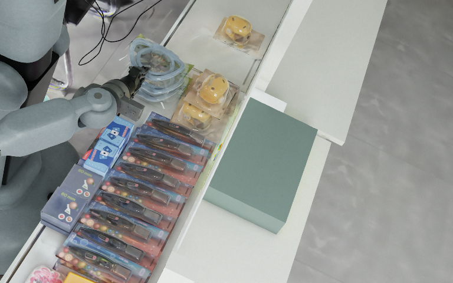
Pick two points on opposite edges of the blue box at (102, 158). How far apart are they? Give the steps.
Real size ≈ 6.2 cm
Edge pixels: (91, 151), (111, 163)
Size in pixels = √((111 - 91)² + (163 - 151)²) = 23 px
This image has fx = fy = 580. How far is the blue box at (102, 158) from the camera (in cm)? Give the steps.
Depth = focal length × real size / size in pixels = 580 × 6.2 / 23 = 156.3 cm
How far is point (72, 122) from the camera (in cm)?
133.0
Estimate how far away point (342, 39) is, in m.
2.175
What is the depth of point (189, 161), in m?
1.623
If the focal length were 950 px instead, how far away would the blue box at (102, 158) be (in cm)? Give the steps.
Depth = focal length × real size / size in pixels = 950 × 6.2 / 23 = 256.1 cm
